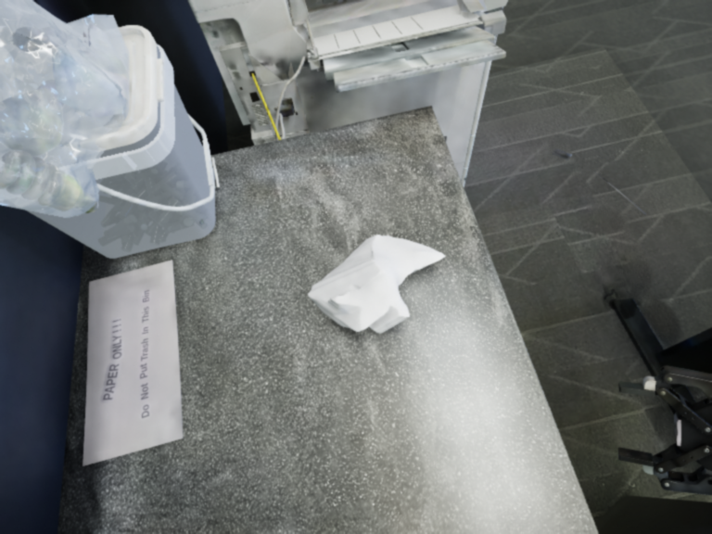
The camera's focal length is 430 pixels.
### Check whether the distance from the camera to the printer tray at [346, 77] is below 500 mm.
No

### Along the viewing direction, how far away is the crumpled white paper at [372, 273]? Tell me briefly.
Depth: 559 mm.

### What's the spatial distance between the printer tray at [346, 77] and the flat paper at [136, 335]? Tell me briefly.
Roughly 541 mm in a straight line.

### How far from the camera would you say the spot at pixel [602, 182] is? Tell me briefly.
I'd say 1656 mm.

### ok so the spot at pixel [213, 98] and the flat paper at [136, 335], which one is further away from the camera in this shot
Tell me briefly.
That would be the spot at pixel [213, 98].

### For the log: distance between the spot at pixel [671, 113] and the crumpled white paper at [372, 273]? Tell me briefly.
Roughly 1870 mm in a straight line.

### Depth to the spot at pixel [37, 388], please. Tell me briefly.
It's about 550 mm away.

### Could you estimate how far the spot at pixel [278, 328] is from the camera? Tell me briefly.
Around 619 mm.

